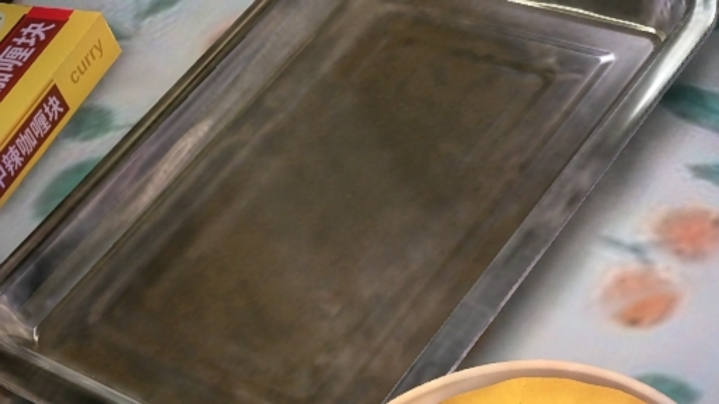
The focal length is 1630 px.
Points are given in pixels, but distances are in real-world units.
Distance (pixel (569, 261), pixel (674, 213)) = 3.7 cm.
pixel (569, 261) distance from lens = 51.5 cm.
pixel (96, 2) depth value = 70.3 cm.
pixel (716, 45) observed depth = 56.5 cm.
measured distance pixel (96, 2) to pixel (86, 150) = 9.7 cm.
